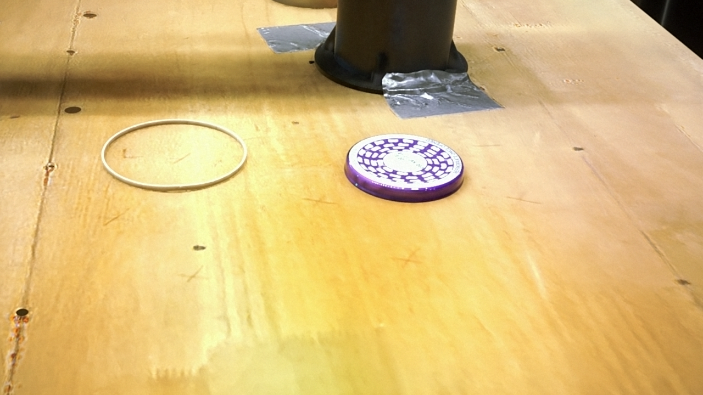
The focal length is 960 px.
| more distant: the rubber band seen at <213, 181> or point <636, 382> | the rubber band seen at <213, 181> |
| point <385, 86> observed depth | 62.0cm |
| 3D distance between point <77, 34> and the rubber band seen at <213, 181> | 23.2cm |
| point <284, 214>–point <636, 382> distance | 19.1cm |
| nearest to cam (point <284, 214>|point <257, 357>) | point <257, 357> |
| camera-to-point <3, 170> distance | 51.0cm |
